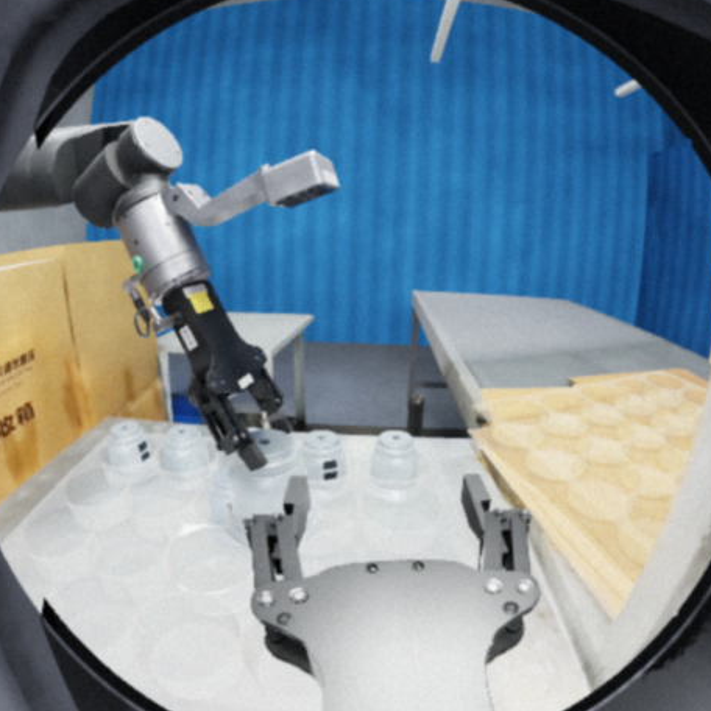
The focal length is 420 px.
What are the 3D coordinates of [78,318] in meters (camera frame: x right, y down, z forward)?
(-0.793, -0.107, 1.006)

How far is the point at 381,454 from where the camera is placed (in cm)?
56.7

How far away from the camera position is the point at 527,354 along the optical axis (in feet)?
4.03

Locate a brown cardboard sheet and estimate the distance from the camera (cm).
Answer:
[557, 512], 46.4 cm

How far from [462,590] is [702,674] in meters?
0.12

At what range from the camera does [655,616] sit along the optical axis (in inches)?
7.95

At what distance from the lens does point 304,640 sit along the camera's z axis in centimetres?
9.6

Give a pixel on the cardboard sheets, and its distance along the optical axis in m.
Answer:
(607,599), 0.315 m

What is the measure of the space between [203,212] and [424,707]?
1.015ft

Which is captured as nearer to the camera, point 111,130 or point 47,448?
point 111,130

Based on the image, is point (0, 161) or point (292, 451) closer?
point (0, 161)

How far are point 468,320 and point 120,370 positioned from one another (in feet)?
4.53

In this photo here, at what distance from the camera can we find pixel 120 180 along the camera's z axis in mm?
274

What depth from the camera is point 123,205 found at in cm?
27.8

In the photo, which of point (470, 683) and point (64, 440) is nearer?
point (470, 683)

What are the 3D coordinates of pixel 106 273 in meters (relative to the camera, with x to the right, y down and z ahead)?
(-0.792, -0.260, 1.143)

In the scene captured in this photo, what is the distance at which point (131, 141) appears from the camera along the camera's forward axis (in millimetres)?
268

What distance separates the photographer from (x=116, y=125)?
298 mm

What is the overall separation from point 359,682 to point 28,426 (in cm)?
106.4
